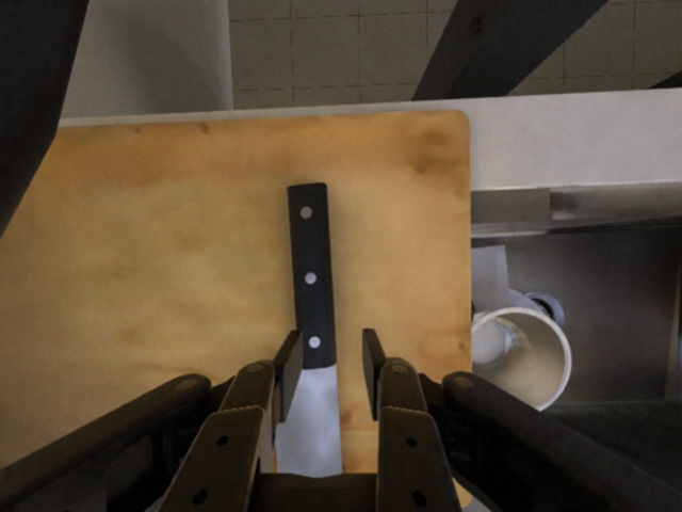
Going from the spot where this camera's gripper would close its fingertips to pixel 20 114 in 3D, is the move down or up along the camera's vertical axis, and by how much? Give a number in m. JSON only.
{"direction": "up", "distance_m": 0.058}

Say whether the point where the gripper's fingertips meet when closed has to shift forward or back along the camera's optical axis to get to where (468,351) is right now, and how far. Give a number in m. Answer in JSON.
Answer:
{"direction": "forward", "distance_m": 0.035}

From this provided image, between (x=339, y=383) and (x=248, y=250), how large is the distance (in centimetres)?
11.8

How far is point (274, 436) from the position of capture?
0.225 ft

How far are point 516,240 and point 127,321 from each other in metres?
0.545

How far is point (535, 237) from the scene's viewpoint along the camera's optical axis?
15.07 inches

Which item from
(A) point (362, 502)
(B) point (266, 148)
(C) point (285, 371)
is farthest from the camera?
(B) point (266, 148)

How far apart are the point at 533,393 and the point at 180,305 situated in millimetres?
450

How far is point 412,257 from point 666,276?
1.996ft

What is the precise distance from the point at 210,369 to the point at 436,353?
0.167 meters

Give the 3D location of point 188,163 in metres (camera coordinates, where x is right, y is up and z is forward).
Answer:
(-0.109, 0.066, 0.145)

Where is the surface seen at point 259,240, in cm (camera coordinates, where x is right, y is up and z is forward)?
(-5.9, 1.1, 14.7)

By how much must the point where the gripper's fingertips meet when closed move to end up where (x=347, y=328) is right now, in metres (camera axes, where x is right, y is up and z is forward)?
(0.010, -0.003, 0.035)

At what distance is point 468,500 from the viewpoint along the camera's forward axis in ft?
0.505

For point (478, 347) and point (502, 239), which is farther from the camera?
point (502, 239)

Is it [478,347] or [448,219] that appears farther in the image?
[478,347]

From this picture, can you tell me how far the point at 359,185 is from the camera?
0.475ft

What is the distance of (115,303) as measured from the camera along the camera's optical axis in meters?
0.150

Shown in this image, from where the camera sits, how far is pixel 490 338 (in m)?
0.340

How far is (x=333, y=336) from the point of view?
0.429 ft

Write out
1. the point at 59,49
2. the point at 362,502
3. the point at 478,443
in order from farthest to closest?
the point at 478,443
the point at 362,502
the point at 59,49

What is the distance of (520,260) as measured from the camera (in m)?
0.385

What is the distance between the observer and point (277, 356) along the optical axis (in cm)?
8.3

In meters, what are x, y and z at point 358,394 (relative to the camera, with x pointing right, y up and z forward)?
(0.013, -0.102, 0.151)

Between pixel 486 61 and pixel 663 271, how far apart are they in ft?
1.667

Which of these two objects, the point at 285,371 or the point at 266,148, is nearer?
the point at 285,371

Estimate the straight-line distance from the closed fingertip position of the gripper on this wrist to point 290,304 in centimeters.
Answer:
5.0
